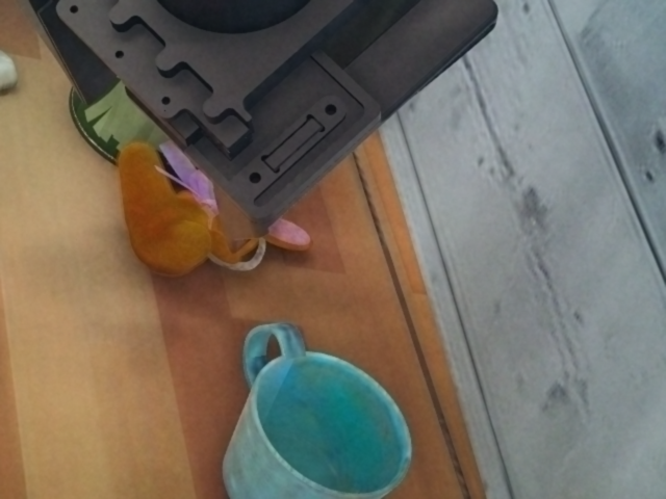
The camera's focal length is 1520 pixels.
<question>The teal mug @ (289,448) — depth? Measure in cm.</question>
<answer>It's roughly 53.6 centimeters from the lens.</answer>
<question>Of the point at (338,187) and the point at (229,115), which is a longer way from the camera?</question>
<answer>The more distant is the point at (338,187).</answer>
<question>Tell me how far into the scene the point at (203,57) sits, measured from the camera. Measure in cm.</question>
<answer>Looks like 42.8 centimeters.</answer>
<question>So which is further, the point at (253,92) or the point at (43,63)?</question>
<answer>The point at (43,63), it's more distant.</answer>
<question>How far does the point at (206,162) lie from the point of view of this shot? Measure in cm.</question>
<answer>I'd say 43.7 centimeters.</answer>
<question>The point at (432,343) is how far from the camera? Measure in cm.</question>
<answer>Roughly 61.4 centimeters.</answer>
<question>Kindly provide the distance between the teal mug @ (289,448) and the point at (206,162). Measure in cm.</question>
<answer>Straight line: 13.9 centimeters.</answer>
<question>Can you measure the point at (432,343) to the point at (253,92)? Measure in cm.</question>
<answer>roughly 21.5 centimeters</answer>
